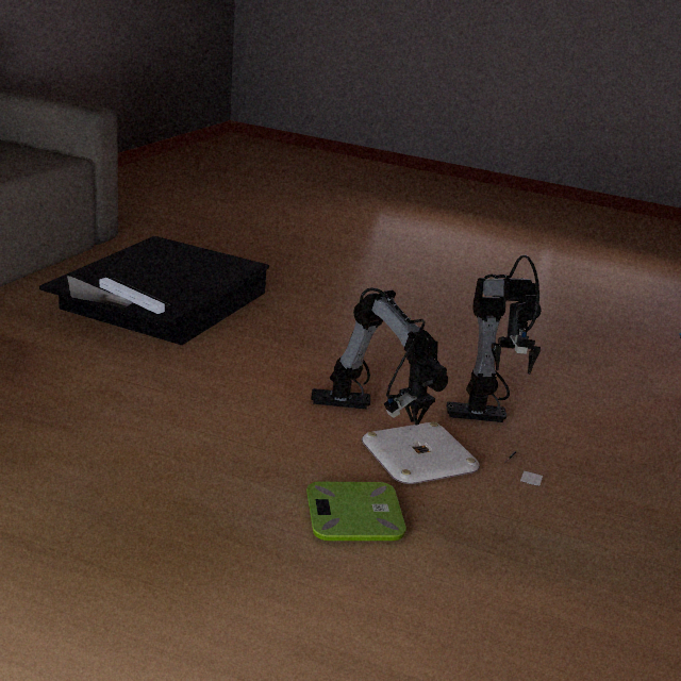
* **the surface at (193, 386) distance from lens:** 3.2 m
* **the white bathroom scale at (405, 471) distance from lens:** 2.8 m
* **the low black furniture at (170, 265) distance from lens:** 3.8 m
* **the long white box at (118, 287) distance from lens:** 3.5 m
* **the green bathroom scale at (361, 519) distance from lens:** 2.5 m
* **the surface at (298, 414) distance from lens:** 3.1 m
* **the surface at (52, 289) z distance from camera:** 3.5 m
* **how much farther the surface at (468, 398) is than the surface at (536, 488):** 0.5 m
